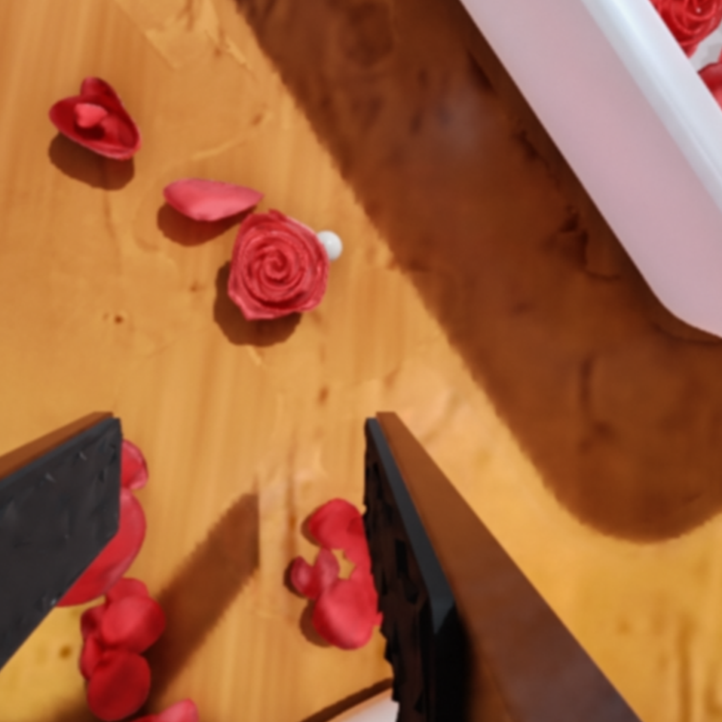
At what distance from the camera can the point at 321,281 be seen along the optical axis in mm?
132

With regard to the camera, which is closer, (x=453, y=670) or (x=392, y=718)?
(x=453, y=670)

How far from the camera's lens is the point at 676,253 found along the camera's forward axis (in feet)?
0.45

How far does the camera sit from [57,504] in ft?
0.21

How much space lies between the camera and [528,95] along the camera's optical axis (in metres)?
0.15

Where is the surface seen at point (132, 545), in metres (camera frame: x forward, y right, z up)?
(0.137, -0.071, -0.052)

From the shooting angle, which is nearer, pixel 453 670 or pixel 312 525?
pixel 453 670

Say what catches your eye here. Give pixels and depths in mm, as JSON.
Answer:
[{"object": "torn rose", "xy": [121, 609], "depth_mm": 139}, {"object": "red petals", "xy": [336, 623], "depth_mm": 152}]

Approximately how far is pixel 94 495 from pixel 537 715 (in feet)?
0.24

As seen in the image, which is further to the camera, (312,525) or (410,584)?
(312,525)

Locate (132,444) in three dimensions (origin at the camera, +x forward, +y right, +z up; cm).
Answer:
(14.1, -7.6, -2.4)

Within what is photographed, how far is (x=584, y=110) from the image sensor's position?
4.94 inches

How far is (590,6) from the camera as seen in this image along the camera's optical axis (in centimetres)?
8.3

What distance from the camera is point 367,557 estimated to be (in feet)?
0.52

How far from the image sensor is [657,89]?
8.7 centimetres

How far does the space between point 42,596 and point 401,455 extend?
0.05 metres

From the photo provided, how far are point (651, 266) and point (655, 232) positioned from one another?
0.062 feet
